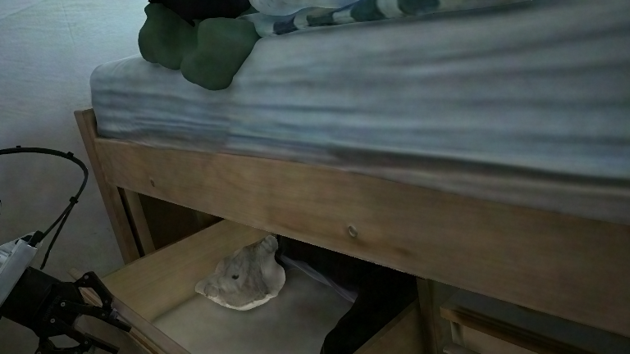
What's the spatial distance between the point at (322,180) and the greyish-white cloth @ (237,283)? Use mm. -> 553
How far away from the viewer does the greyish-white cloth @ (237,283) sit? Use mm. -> 1012
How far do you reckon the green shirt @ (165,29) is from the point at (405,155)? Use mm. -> 442
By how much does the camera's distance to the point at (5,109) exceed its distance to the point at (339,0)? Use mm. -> 551
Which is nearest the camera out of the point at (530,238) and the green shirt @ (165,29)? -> point at (530,238)
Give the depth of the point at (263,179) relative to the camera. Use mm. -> 620
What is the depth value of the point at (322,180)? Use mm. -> 535
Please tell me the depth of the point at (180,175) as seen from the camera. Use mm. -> 800
